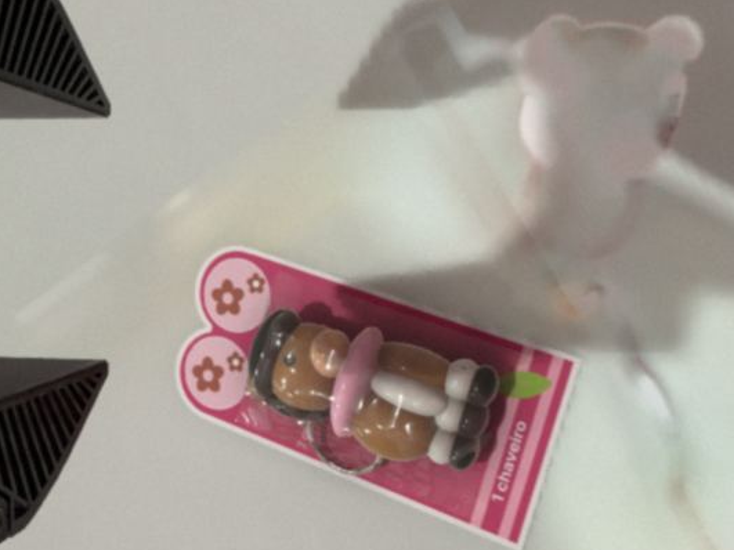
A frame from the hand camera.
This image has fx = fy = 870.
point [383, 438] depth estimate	25.4 cm
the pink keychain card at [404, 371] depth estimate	25.1 cm
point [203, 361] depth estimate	30.0 cm
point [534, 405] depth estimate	26.1 cm
